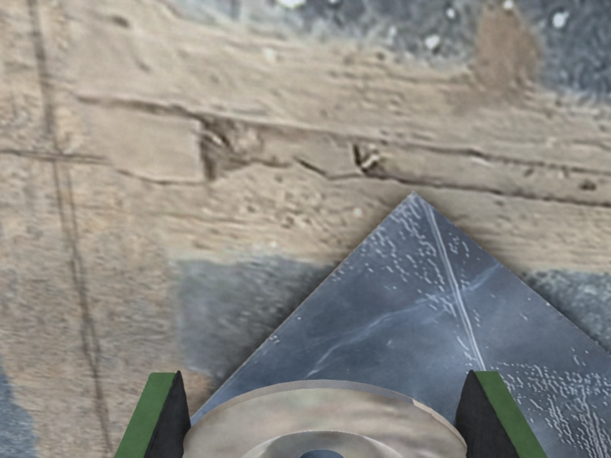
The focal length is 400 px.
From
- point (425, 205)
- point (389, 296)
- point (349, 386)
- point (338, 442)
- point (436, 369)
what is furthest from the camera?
point (436, 369)

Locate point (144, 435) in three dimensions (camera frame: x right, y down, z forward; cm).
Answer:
(-4.0, 5.1, 9.8)

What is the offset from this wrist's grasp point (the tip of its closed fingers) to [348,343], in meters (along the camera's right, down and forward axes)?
(0.018, 0.014, 0.078)

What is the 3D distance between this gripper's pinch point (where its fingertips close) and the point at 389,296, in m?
0.076

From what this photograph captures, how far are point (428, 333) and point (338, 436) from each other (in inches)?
3.93

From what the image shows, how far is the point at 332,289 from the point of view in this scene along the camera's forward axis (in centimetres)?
19.3

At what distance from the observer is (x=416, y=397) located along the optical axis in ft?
0.780

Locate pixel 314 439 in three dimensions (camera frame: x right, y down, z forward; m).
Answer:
(0.003, 0.070, 0.133)

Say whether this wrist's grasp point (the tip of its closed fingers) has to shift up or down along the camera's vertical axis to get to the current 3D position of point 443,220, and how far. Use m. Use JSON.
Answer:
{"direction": "up", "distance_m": 0.051}

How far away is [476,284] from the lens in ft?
0.656

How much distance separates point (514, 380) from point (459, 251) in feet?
0.343

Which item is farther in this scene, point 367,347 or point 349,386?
point 367,347

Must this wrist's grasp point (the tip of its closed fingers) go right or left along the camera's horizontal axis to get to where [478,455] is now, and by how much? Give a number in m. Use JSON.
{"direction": "right", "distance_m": 0.042}

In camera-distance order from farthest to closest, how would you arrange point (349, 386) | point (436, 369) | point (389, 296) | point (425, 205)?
point (436, 369) > point (389, 296) > point (425, 205) > point (349, 386)

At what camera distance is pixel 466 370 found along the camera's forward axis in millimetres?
229

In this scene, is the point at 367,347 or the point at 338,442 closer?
the point at 338,442

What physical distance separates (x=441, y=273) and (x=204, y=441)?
0.131 metres

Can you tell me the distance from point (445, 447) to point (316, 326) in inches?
3.77

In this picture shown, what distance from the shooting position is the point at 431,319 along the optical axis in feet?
0.686

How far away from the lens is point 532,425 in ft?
0.833

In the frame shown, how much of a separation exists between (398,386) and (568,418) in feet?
0.385

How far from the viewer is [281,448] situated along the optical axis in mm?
135

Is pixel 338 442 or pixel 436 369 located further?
pixel 436 369

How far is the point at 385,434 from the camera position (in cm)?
11.5

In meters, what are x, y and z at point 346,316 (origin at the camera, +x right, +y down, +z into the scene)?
(0.021, 0.045, 0.203)

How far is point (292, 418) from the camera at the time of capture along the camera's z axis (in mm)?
113

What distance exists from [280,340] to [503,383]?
11.7 cm
